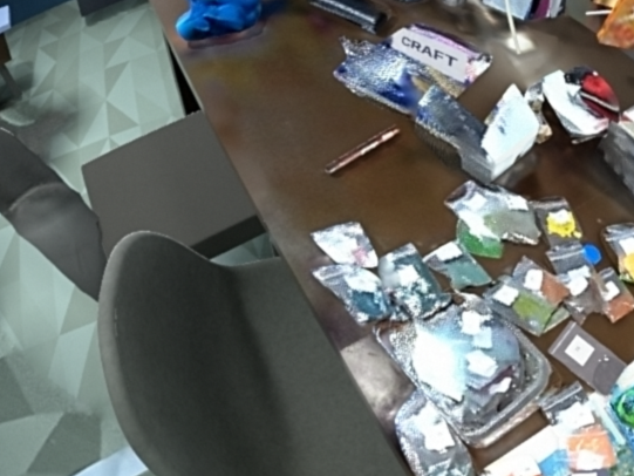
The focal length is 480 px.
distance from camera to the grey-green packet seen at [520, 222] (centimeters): 59.5
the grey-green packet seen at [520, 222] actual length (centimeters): 12.5
